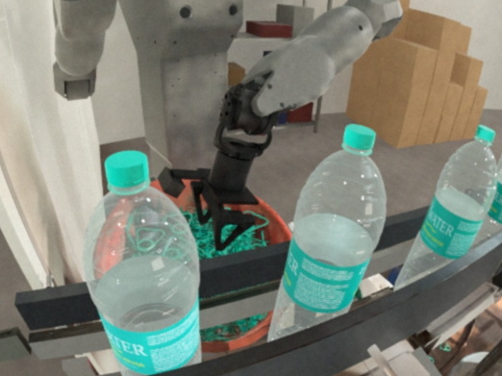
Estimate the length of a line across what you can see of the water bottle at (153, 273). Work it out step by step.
Physical size: about 8.7 cm
Edges: (88, 287), (199, 264)
Apparent size = sqrt((199 - 88)^2 + (287 - 264)^2) = 113 px
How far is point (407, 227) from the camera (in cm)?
47.0
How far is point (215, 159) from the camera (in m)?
0.476
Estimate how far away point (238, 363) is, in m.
0.281
